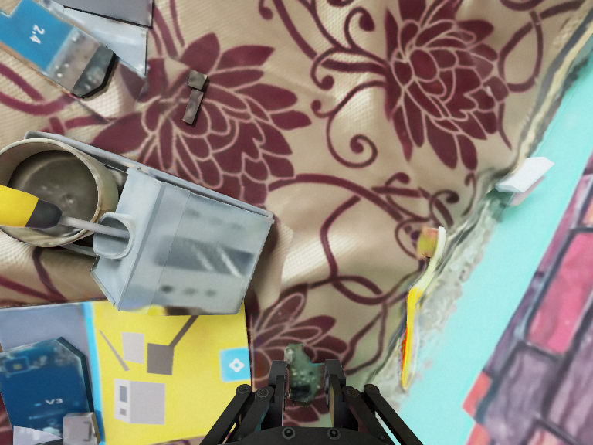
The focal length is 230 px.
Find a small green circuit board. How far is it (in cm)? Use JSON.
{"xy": [296, 358], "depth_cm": 13.8}
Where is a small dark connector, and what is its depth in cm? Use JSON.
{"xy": [196, 93], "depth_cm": 18.0}
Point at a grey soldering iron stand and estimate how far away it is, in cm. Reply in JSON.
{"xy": [185, 223], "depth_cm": 12.4}
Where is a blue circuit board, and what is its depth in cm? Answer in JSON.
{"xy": [25, 42], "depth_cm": 16.0}
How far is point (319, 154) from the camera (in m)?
0.20
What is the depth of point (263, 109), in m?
0.19
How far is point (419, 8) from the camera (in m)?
0.20
